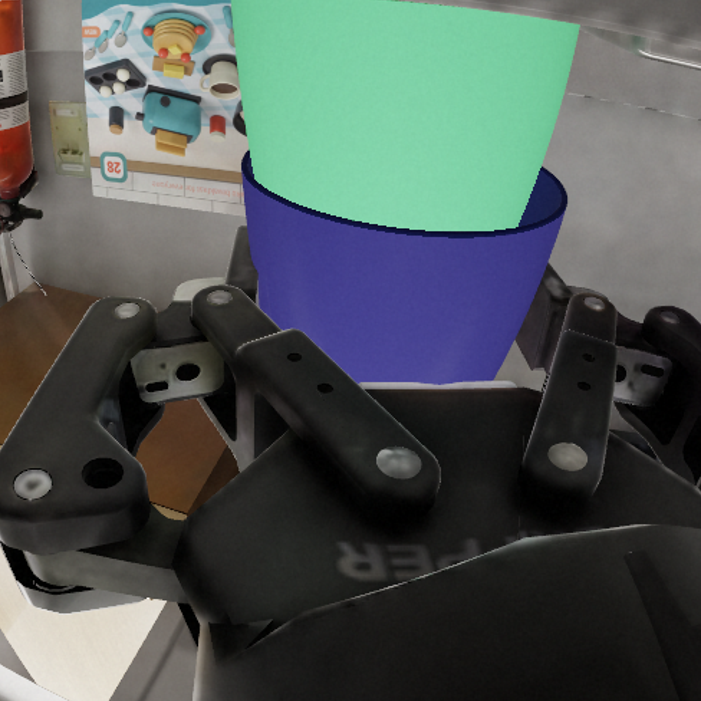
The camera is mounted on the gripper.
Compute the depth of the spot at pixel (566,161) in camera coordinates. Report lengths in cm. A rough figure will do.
66 centimetres

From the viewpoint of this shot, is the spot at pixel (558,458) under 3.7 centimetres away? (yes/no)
no

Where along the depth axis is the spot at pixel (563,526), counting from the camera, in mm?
81 millimetres

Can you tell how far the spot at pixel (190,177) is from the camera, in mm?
566 millimetres

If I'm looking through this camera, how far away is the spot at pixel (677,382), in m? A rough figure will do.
0.13 metres

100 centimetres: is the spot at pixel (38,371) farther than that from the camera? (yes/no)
no

